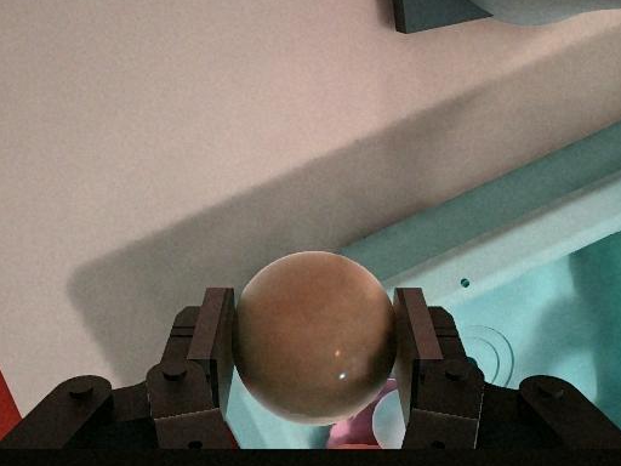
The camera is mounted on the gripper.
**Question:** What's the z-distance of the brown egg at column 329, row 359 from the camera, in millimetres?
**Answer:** About 172 mm

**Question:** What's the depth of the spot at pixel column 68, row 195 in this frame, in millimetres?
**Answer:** About 401 mm

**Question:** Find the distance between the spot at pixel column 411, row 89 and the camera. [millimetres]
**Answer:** About 427 mm

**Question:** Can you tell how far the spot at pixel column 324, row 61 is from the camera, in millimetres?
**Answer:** About 410 mm

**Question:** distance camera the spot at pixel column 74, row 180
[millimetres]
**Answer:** About 399 mm

